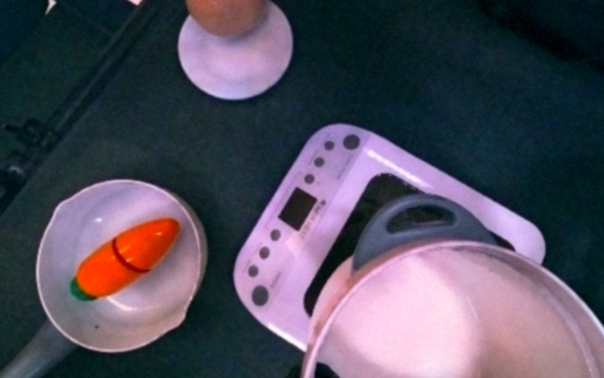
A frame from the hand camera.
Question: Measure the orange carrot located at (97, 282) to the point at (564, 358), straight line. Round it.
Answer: 0.25m.

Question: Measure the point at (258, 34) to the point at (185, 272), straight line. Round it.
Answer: 0.21m.

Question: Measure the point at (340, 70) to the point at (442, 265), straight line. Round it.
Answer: 0.17m.

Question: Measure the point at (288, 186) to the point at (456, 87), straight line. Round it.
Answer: 0.17m.

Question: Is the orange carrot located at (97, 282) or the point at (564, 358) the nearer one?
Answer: The point at (564, 358).

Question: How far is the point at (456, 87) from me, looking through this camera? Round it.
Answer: 0.20m.

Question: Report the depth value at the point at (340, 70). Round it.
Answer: 0.20m.

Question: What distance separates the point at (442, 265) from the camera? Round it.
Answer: 0.13m.

